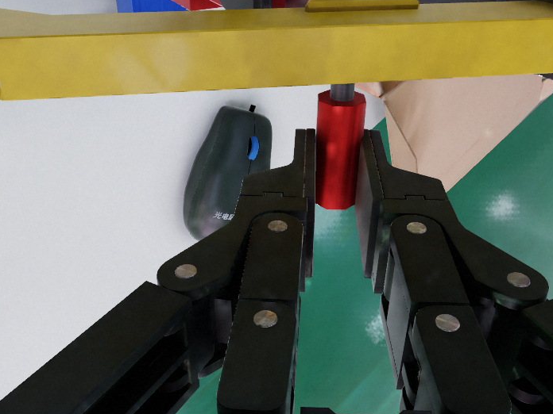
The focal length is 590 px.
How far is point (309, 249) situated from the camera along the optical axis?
135 millimetres

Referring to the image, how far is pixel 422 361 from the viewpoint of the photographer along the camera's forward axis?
0.301 feet

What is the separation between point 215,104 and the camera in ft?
1.41

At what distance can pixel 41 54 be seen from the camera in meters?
0.11

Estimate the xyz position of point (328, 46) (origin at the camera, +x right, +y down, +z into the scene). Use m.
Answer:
(0.010, -0.032, 0.118)

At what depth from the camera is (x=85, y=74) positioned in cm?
11.3

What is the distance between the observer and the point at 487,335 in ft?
0.36

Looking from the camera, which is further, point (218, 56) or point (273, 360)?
point (218, 56)

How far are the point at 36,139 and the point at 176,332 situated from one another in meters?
0.30

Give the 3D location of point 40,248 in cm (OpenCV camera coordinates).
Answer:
(-15.7, 2.8, 39.8)

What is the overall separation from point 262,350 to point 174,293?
0.065ft

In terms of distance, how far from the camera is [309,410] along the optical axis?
0.262ft

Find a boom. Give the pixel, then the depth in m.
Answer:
[409,36], 0.119 m

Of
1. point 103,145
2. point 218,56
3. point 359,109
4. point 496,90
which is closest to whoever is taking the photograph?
point 218,56

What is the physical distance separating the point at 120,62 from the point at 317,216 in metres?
1.60

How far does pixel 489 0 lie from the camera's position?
147 millimetres

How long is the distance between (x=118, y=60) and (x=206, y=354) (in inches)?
2.27

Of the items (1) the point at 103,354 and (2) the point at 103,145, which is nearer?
(1) the point at 103,354
